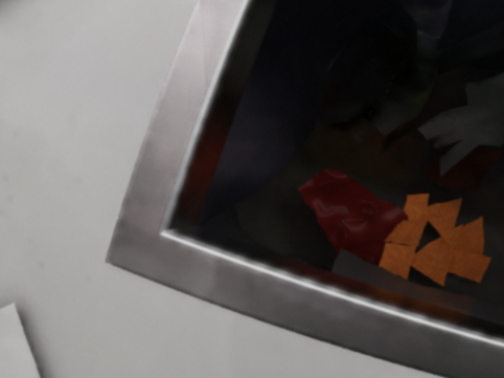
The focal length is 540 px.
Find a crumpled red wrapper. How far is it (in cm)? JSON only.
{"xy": [357, 216], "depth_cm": 51.4}
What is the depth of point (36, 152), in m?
0.18
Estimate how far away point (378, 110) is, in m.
0.56
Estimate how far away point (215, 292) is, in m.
0.18
